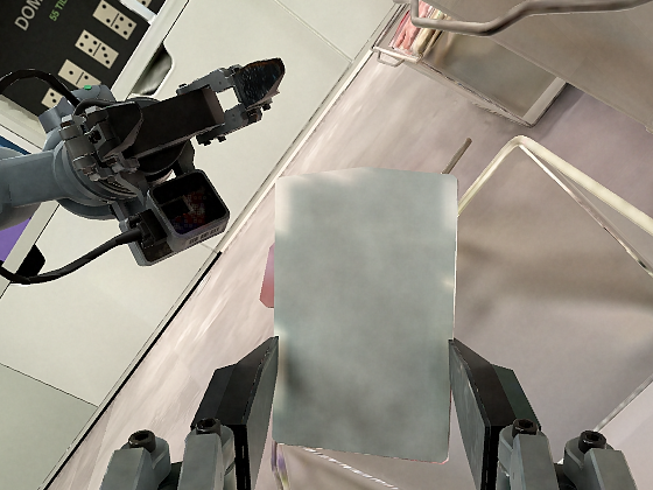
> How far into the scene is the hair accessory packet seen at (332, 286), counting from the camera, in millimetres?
The hair accessory packet seen at (332, 286) sits about 193 millimetres away.
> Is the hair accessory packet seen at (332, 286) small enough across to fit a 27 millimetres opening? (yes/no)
No
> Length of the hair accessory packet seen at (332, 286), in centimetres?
It comes to about 9 centimetres.
